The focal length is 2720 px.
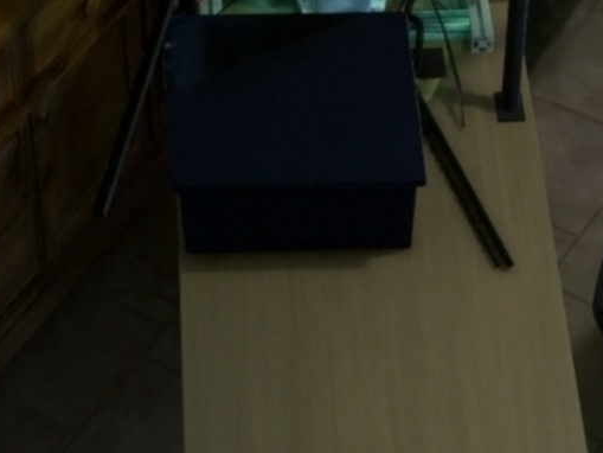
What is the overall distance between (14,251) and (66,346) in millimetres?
290

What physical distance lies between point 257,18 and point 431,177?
1.292 ft

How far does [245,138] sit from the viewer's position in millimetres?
4342

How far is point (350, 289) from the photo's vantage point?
14.313ft

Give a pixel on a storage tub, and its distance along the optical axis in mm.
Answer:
(334, 84), 4428 mm

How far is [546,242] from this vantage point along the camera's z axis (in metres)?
4.435

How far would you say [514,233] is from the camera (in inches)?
175.19

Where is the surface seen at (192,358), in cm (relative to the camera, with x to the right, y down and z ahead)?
(-17.1, 20.7, 426.2)

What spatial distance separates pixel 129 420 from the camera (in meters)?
5.182

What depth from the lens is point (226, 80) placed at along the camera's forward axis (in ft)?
14.546

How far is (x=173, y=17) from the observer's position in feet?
14.885

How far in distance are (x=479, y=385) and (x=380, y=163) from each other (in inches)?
15.23

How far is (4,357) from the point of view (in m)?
5.191

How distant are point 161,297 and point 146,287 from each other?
40 millimetres

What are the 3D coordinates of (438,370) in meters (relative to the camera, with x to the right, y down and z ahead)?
(0.214, 0.224, 4.247)
